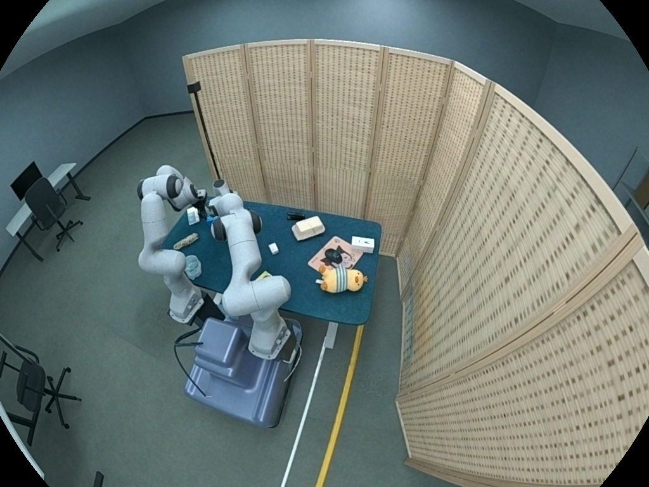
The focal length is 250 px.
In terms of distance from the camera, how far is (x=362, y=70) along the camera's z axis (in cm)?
121.9

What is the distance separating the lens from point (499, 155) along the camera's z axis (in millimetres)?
721

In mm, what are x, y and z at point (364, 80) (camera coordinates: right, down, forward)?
(236, -958, 1261)

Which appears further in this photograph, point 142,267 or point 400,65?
point 400,65

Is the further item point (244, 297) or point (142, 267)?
point (142, 267)

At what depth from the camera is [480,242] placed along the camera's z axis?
0.85 metres

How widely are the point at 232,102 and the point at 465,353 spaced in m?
2.12

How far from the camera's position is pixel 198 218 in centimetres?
161.0

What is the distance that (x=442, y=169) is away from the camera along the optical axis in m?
1.28

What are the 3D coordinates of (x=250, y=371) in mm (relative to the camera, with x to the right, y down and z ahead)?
(-411, 711, 1247)

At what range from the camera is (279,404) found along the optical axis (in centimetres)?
130.3

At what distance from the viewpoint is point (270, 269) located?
4.486 ft

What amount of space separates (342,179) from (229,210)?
1.11 m

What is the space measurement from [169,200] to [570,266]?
160.9 cm

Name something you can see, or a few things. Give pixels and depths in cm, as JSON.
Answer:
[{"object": "yellow plush toy", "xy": [342, 278], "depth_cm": 120.6}]

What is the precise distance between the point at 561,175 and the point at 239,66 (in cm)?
188.8

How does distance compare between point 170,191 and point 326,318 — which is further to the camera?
point 326,318

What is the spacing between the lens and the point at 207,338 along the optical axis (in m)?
1.07
